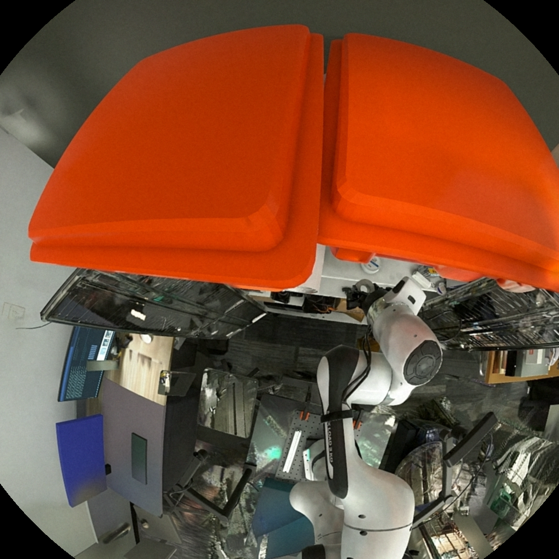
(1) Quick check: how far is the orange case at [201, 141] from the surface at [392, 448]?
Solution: ~244 cm
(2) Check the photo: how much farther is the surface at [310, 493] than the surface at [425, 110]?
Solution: ~29 cm
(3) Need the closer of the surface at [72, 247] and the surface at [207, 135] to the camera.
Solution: The surface at [207, 135]
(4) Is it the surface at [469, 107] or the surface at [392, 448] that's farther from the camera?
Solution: The surface at [392, 448]
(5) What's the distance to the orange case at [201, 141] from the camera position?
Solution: ~15 cm
